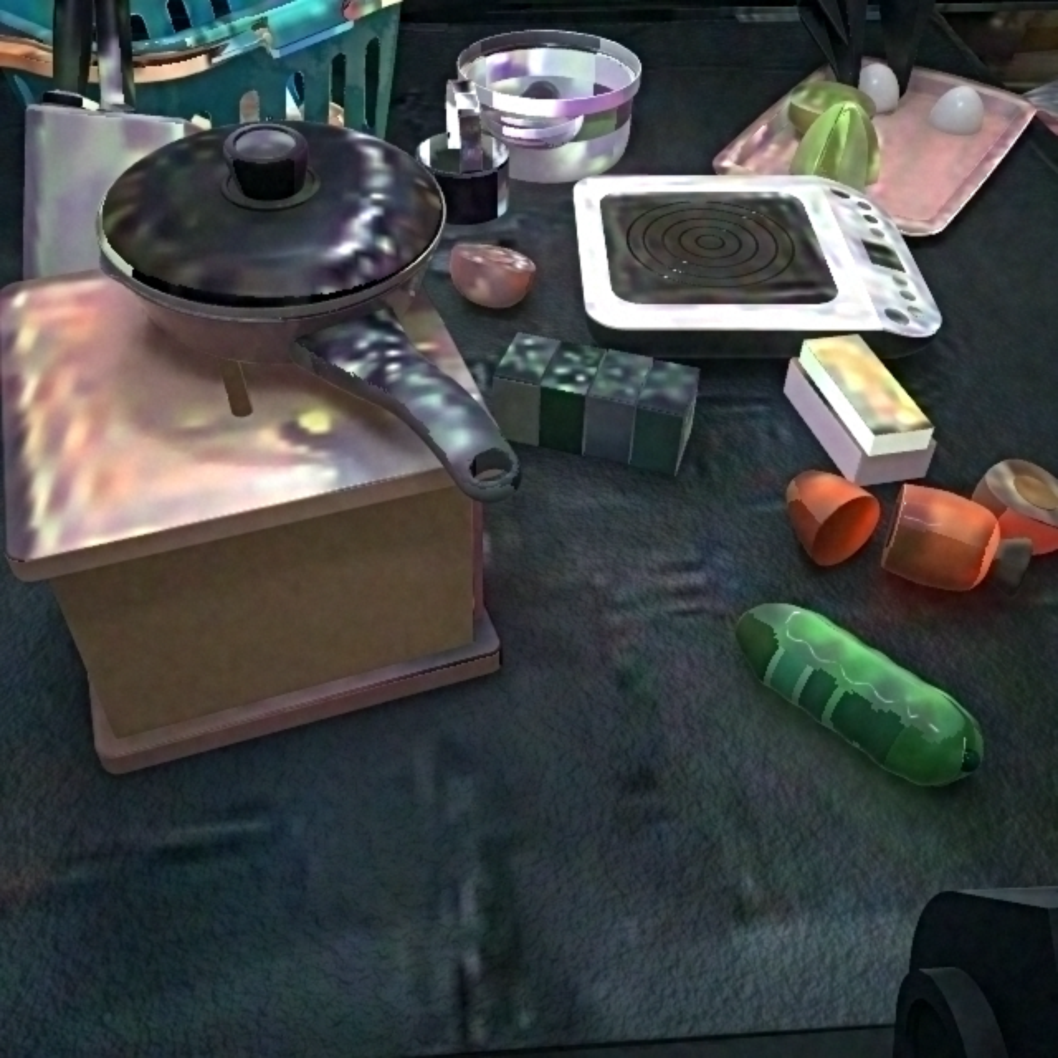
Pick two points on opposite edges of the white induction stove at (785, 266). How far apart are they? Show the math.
Real size: about 18.3 cm
Edges: (578, 266), (917, 266)
Size in the image = 917 - 578 = 339 px
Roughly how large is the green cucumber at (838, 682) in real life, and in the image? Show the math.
Real size: about 9.4 cm
Edges: (739, 620), (976, 769)
Size in the image = sqrt((976 - 739)^2 + (769 - 620)^2) = 280 px
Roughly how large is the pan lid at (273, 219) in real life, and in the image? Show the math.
Real size: about 11.1 cm
Edges: (95, 219), (445, 219)
Size in the image = 445 - 95 = 350 px
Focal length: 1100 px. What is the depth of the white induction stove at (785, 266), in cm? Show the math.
Distance from the camera = focal length * real size / size in the image = 1100 * 18.3 / 339 = 59.4 cm
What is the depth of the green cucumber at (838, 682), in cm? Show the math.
Distance from the camera = focal length * real size / size in the image = 1100 * 9.4 / 280 = 36.9 cm
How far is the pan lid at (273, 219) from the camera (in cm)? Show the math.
Distance from the camera = focal length * real size / size in the image = 1100 * 11.1 / 350 = 34.9 cm
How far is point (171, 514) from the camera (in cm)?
31.9
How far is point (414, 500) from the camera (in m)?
0.352
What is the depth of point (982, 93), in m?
0.768
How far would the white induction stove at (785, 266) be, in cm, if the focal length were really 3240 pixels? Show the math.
Distance from the camera = focal length * real size / size in the image = 3240 * 18.3 / 339 = 174.9 cm
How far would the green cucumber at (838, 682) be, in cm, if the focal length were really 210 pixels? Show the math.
Distance from the camera = focal length * real size / size in the image = 210 * 9.4 / 280 = 7.0 cm
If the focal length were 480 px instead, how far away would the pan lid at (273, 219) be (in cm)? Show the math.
Distance from the camera = focal length * real size / size in the image = 480 * 11.1 / 350 = 15.2 cm
